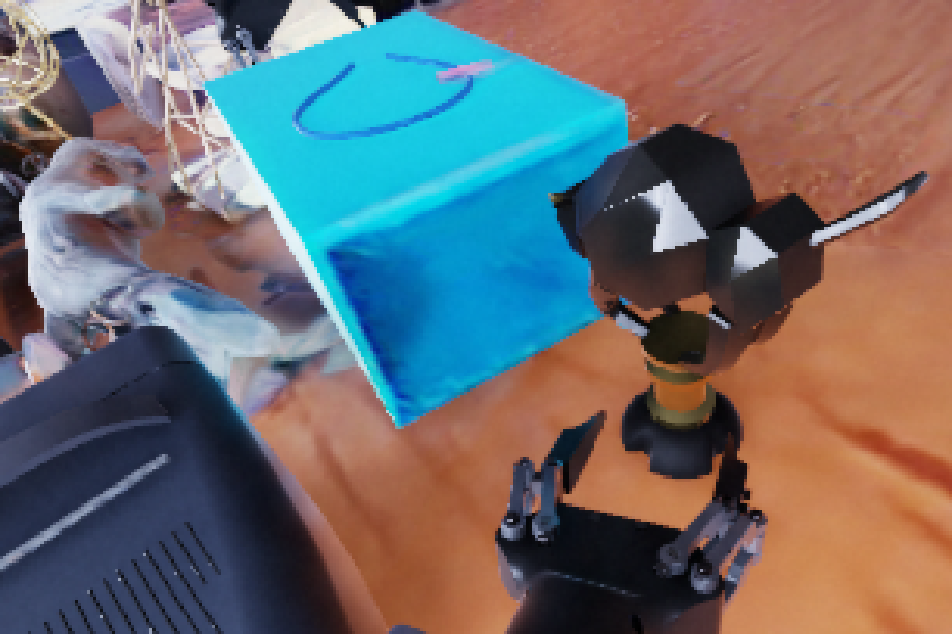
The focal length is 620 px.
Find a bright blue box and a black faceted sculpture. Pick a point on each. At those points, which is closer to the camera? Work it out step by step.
Bright blue box: pixel (496, 290), depth ≈ 41.9 cm
Black faceted sculpture: pixel (689, 194), depth ≈ 25.2 cm
Compare the depths: 25.2 < 41.9
Closer to the camera: black faceted sculpture
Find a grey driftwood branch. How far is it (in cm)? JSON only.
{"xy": [82, 243], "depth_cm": 53.5}
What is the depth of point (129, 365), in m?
0.287
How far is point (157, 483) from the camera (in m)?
0.245
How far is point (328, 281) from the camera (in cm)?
35.2
